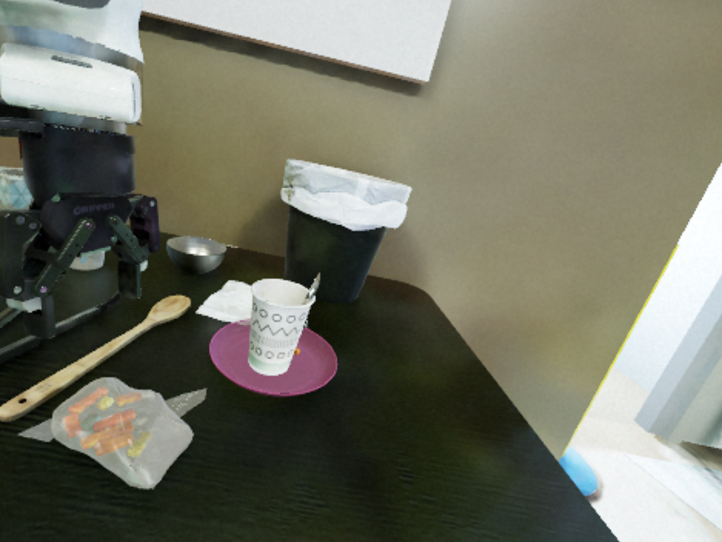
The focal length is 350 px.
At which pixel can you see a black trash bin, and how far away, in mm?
[339, 216], 650 mm

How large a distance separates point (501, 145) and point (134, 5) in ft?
2.988

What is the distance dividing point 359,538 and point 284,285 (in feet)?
1.009

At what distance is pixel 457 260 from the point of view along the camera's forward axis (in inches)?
41.58

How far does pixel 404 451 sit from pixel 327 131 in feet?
2.477

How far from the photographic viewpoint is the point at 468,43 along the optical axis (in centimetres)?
86.6

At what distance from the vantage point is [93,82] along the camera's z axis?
180 millimetres

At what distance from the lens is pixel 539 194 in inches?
40.14

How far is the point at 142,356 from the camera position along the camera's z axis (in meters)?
0.435

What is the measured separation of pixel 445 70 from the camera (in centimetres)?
87.9

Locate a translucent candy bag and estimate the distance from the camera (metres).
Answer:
[105, 425], 0.301 metres

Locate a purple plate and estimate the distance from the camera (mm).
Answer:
[237, 368], 464 mm

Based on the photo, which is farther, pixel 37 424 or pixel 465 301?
pixel 465 301

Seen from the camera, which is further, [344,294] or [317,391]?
[344,294]

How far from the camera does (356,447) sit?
40.8 centimetres

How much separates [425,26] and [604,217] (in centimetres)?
72.1

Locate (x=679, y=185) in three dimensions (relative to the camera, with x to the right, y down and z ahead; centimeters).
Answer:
(85.4, -24.0, 106.2)

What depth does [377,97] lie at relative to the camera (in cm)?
87.8

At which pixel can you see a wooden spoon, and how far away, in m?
[33,398], 0.320 m

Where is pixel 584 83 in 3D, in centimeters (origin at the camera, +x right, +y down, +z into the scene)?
(54.5, -47.7, 93.6)

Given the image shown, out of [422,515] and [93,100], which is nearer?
[93,100]
